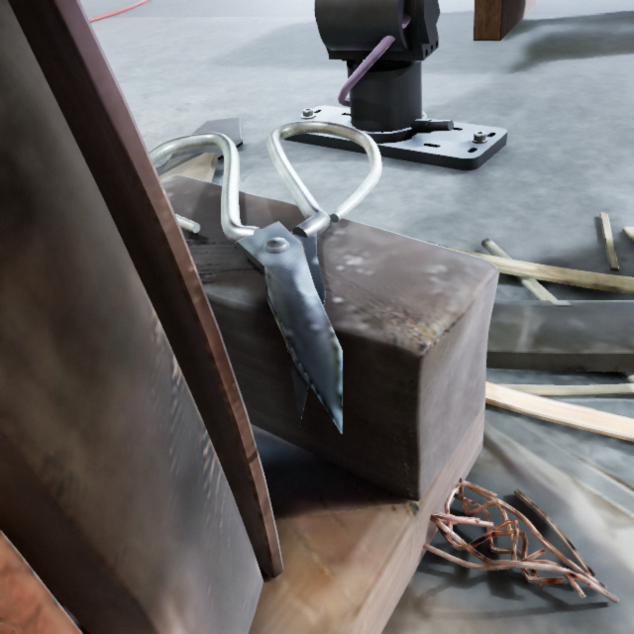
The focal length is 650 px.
The metal scissors located at 309,339 is how far from the camera? (in inches) Roughly is fine.
Depth: 7 inches.
what depth is the long pale strip located at 562,389 at
(in inches) Roughly is fine.
Approximately 12 inches.
Between the point at 84,236 and the point at 486,524, how much farther out is the latter? (in inches) Roughly is fine.
Around 5 inches deeper.
Depth reading at the light wooden strip located at 613,286? (in inches) Roughly is fine.
Its depth is about 14 inches.
what is distance between the point at 280,414 and the long pale strip located at 562,389
(in inches) Roughly is fine.
Looks like 6 inches.
How much depth separates the point at 86,310 from the point at 463,321? (in inches) Roughly is fine.
4 inches.
Which has the lower depth value, the point at 354,369 or the point at 71,327?
The point at 71,327.
Could you estimate how far the point at 280,414 is from the camera? (in inches) Roughly is fine.
Roughly 10 inches.
